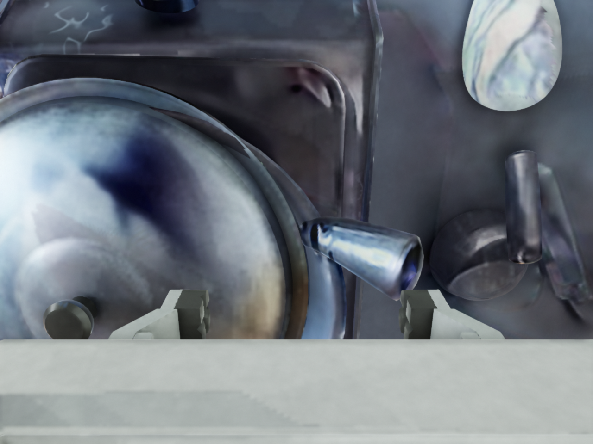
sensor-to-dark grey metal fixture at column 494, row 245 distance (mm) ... 481
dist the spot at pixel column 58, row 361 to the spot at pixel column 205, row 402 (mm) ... 45
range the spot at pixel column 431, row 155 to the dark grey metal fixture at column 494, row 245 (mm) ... 113
